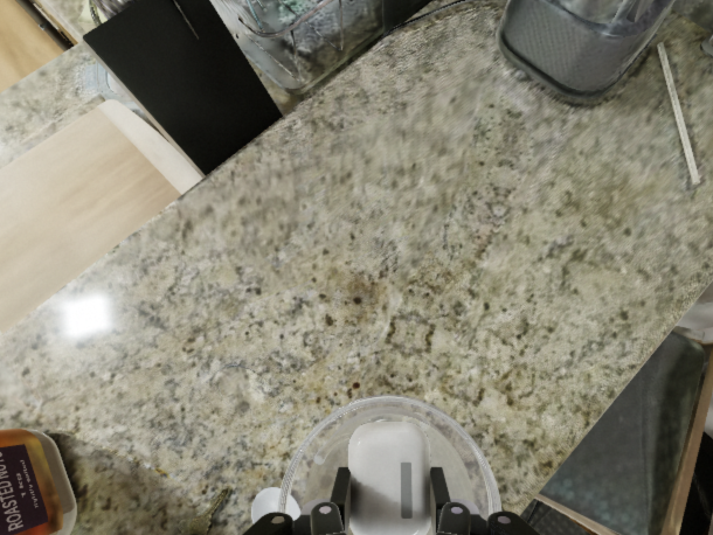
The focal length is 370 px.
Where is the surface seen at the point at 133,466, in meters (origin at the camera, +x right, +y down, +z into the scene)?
(-0.210, 0.191, 0.353)

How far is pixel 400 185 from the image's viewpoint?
431 millimetres

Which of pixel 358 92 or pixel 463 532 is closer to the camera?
pixel 463 532

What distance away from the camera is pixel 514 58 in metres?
0.465

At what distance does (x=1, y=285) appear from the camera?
0.526 meters

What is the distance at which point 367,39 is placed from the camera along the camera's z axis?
2.112 ft

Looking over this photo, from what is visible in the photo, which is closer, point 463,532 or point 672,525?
point 463,532

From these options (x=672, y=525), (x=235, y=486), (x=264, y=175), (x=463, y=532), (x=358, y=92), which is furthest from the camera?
(x=672, y=525)

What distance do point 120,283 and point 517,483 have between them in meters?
0.454

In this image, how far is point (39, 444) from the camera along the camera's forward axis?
1.122ft

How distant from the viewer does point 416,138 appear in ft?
1.478

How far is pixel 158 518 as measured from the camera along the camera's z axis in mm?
336

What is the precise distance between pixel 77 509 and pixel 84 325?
0.176m

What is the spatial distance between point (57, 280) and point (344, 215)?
404 millimetres

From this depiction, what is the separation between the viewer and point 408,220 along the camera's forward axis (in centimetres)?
41.5

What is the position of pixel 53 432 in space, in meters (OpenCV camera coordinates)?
(-0.293, 0.162, 0.370)

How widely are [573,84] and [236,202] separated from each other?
1.390 feet

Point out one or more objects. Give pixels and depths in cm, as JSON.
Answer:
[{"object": "knife block", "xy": [216, 98], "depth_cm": 46.8}, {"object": "chair", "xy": [635, 453], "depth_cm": 60.2}, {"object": "small white case", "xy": [379, 491], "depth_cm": 17.7}]
